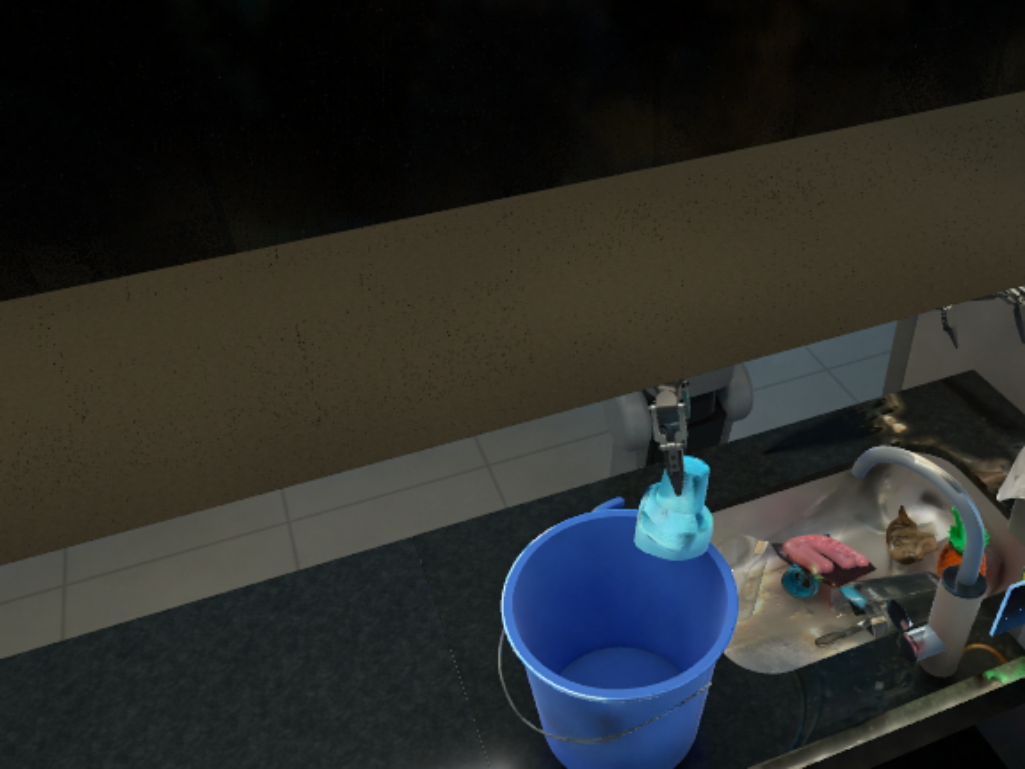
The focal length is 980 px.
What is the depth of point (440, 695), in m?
1.365
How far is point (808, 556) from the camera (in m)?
1.657
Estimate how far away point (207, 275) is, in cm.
84.3
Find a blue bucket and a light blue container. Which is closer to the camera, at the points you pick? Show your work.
Blue bucket: at (629, 666), depth ≈ 138.6 cm
Light blue container: at (662, 518), depth ≈ 114.8 cm
Compare the depths: 114.8 < 138.6
Closer: light blue container
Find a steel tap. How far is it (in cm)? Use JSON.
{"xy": [938, 631], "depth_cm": 131.9}
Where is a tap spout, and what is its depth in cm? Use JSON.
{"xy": [928, 472], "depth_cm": 122.8}
